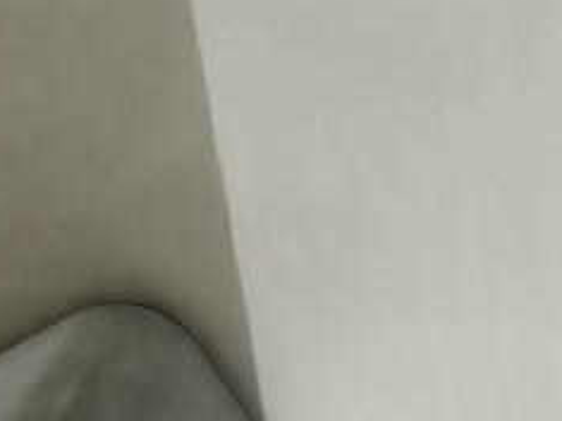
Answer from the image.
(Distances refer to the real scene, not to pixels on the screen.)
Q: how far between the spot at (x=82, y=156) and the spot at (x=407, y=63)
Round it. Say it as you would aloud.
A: five inches
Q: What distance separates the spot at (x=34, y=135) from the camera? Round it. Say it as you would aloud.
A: thirteen inches
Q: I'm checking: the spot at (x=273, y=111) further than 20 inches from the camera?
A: no
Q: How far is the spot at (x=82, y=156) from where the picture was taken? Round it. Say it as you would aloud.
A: thirteen inches
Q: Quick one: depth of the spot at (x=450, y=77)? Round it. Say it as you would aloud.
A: thirteen inches
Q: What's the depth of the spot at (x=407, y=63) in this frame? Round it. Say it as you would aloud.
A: thirteen inches
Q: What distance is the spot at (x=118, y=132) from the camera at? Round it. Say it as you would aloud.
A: thirteen inches
